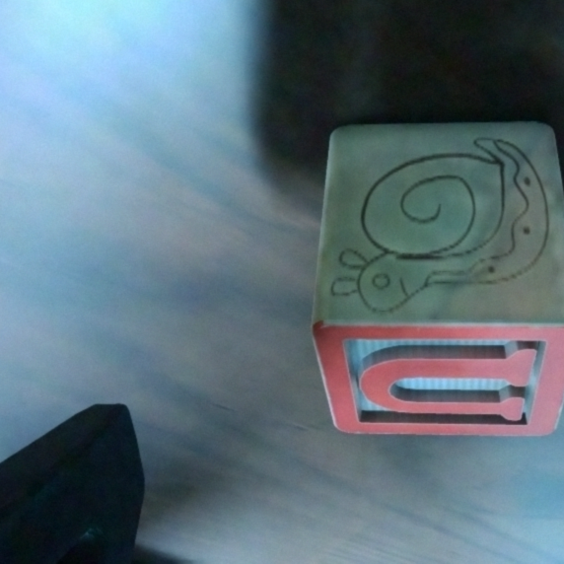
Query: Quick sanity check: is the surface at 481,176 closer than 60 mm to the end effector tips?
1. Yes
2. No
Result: 1
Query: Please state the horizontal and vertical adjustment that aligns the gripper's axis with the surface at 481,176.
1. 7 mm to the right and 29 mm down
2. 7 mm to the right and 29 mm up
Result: 2
